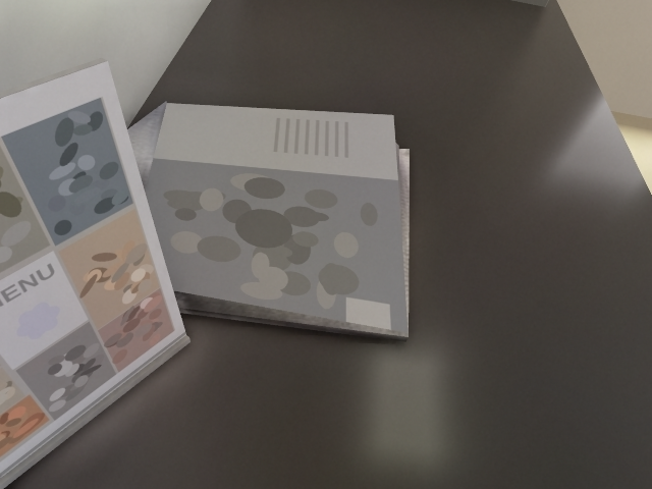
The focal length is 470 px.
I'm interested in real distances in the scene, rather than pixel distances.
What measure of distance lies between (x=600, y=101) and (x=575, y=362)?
0.473m

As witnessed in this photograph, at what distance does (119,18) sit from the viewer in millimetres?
448

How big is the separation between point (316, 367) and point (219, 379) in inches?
2.86

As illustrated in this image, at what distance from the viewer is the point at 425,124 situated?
0.591 meters

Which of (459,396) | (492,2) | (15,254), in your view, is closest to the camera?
(15,254)

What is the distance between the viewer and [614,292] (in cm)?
45.3

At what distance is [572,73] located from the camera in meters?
0.739

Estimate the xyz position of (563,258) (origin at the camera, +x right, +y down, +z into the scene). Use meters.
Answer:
(0.240, 0.014, 0.474)

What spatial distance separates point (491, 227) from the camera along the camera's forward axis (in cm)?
48.8

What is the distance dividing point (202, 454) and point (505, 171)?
44.2 cm

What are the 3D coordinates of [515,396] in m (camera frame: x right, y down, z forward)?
(0.149, 0.119, 0.368)

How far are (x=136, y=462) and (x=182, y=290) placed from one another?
125 millimetres

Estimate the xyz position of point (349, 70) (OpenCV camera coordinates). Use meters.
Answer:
(0.033, -0.240, 0.650)

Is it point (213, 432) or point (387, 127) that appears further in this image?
point (387, 127)

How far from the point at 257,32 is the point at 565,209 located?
483 millimetres

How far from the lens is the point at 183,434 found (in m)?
0.316

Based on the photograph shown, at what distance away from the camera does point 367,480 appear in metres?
0.314

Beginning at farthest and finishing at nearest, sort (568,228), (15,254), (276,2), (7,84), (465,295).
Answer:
(276,2) > (568,228) > (465,295) > (7,84) > (15,254)

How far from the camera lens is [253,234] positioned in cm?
41.5

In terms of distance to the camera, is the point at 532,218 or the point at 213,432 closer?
the point at 213,432

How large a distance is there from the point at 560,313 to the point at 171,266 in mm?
346

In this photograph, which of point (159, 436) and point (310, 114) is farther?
point (310, 114)

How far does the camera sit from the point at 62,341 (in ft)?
0.873
